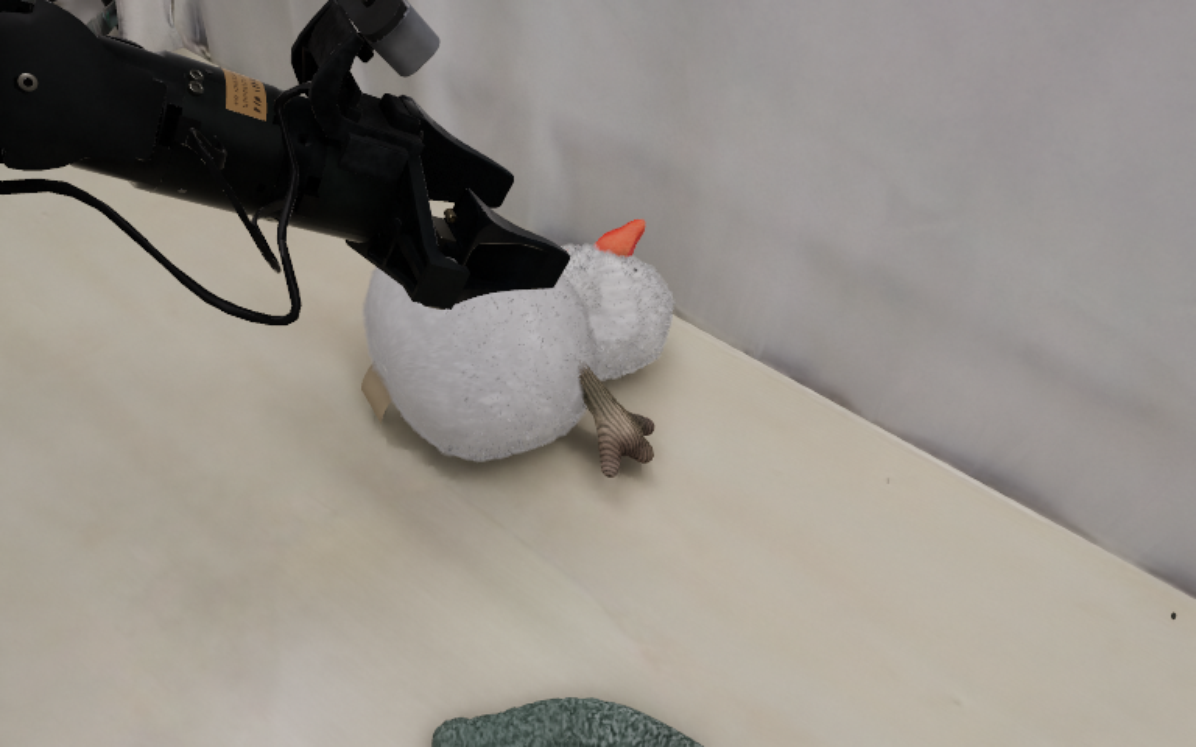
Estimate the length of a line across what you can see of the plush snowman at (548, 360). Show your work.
Real span ≈ 20.4 cm
Opposite edges: (364, 393), (667, 340)
Span in pixels = √((667 - 364)² + (393 - 340)²) = 308 px
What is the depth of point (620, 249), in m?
0.623
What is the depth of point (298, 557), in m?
0.546
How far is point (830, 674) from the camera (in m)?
0.528
